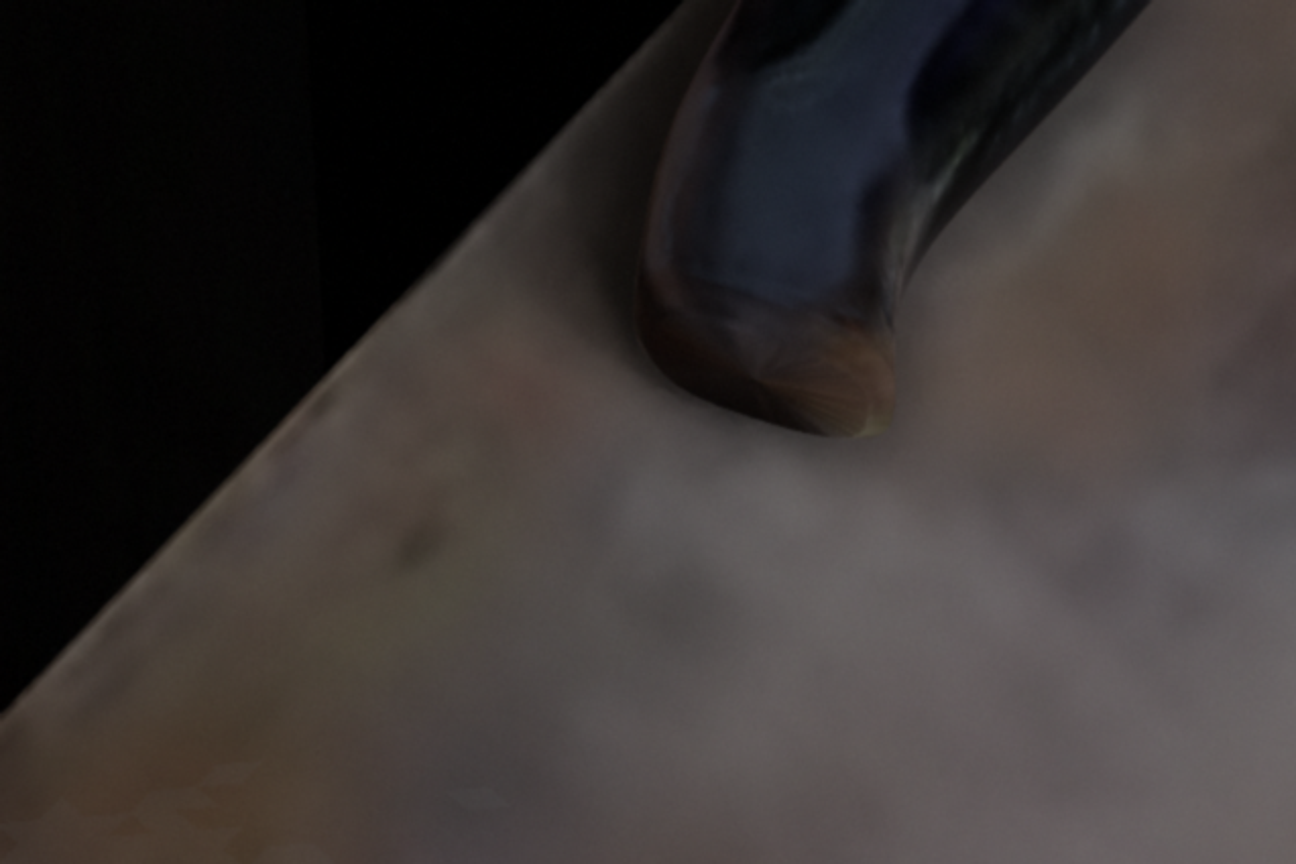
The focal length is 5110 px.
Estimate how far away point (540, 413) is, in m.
0.500
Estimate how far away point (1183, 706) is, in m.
0.494
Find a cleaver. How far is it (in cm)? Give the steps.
Position in the image: (849, 192)
Opposite edges: (702, 61), (954, 217)
Size in the image = √((954 − 702)² + (217 − 61)²) = 296 px
Actual size ≈ 2.9 cm
Depth = focal length × actual size ÷ size in the image = 5110 × 2.9 ÷ 296 = 50.1 cm
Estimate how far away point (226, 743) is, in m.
0.487
